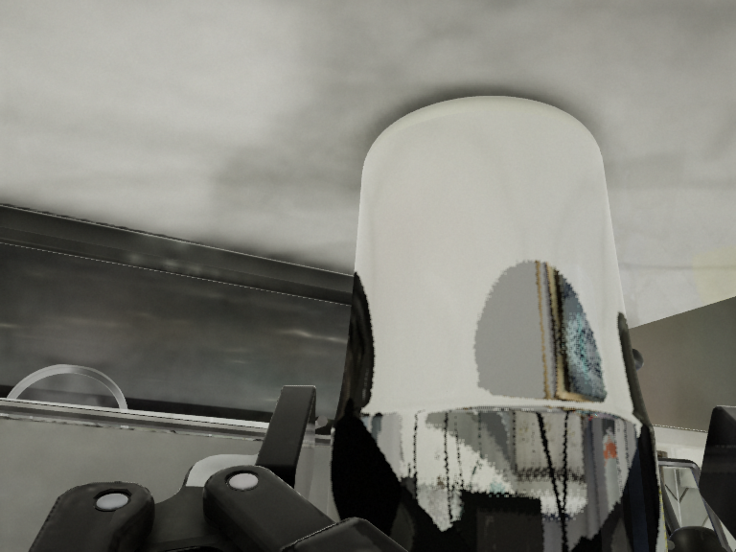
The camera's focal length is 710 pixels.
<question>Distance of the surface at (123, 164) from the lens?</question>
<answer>189 millimeters</answer>
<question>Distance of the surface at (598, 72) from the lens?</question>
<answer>146 millimeters</answer>
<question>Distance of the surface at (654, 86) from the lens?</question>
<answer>151 millimeters</answer>
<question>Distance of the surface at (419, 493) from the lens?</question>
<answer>121 millimeters</answer>
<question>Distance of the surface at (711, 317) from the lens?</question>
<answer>783 millimeters</answer>
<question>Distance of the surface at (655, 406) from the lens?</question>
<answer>709 millimeters</answer>
